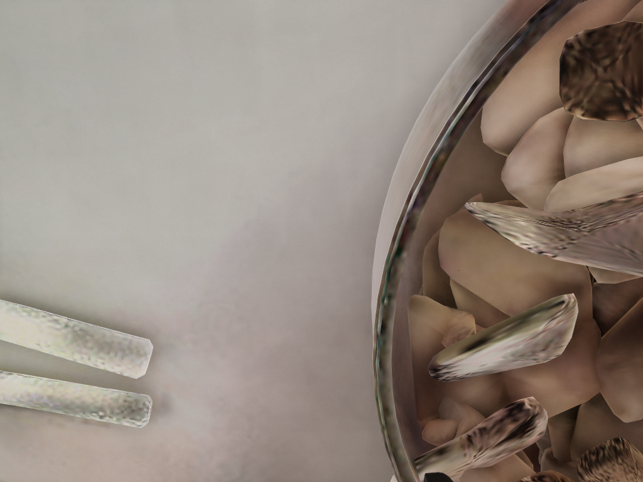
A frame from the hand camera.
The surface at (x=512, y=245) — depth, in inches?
About 6.5 inches
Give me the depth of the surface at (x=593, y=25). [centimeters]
About 15.1 centimeters
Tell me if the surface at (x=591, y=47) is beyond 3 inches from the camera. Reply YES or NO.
YES
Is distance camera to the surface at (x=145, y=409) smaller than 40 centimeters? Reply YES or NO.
YES
